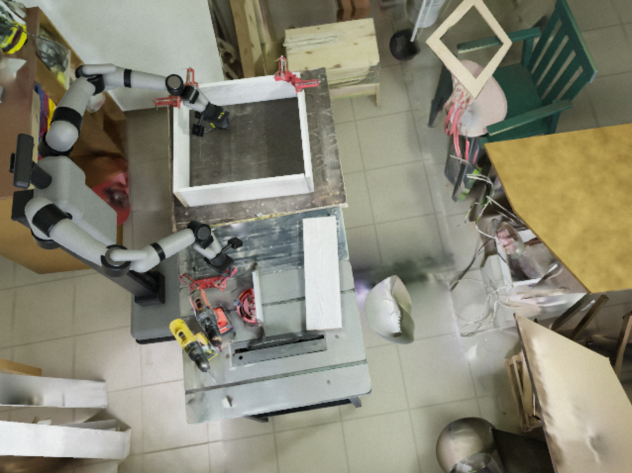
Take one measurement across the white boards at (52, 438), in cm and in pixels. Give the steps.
Actual span ≈ 12.8 cm
Endpoints: (51, 455), (53, 425)
Span in the image = √((53 − 51)² + (455 − 425)²) = 30 px
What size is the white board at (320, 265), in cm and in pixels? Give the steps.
Actual span ≈ 45.5 cm
Endpoints: (318, 217), (324, 330)
Span in the image = √((324 − 318)² + (330 − 217)²) = 113 px
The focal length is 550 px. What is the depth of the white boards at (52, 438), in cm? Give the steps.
Distance from the camera = focal length × actual span ÷ span in the image = 550 × 12.8 ÷ 30 = 234.7 cm
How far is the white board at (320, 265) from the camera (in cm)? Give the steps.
Distance from the camera = focal length × actual span ÷ span in the image = 550 × 45.5 ÷ 113 = 221.5 cm
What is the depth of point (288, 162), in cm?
227.9
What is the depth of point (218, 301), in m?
2.114
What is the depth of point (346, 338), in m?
2.036
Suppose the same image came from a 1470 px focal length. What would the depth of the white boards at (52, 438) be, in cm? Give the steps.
Distance from the camera = focal length × actual span ÷ span in the image = 1470 × 12.8 ÷ 30 = 627.2 cm
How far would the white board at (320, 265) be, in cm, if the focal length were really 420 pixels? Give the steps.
Distance from the camera = focal length × actual span ÷ span in the image = 420 × 45.5 ÷ 113 = 169.1 cm
